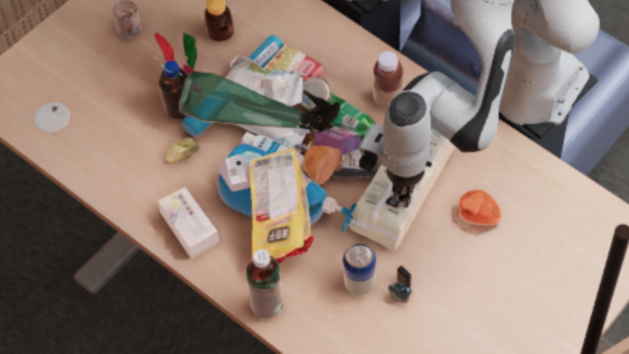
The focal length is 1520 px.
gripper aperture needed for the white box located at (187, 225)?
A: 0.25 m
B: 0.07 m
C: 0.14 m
B
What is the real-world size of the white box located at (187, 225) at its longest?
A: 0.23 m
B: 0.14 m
B
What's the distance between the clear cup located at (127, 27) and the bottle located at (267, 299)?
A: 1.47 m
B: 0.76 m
B
